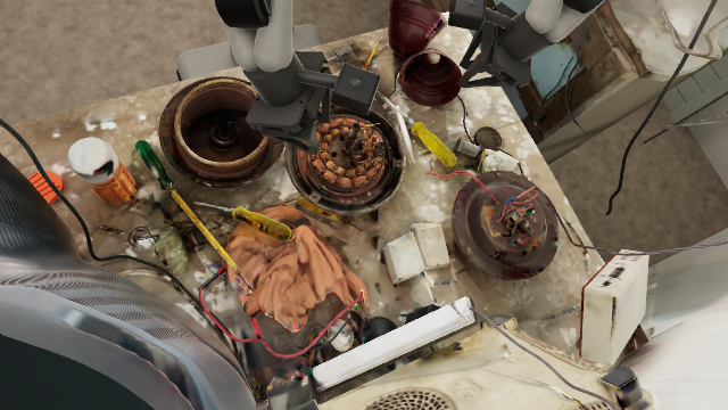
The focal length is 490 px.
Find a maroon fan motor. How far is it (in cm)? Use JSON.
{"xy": [481, 221], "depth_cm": 78.3}
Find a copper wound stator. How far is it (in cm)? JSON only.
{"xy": [347, 163], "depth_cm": 77.9}
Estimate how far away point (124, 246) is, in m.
0.732
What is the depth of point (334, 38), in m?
1.849
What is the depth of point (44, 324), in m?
0.286
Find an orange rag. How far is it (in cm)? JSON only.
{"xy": [276, 271], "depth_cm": 70.8}
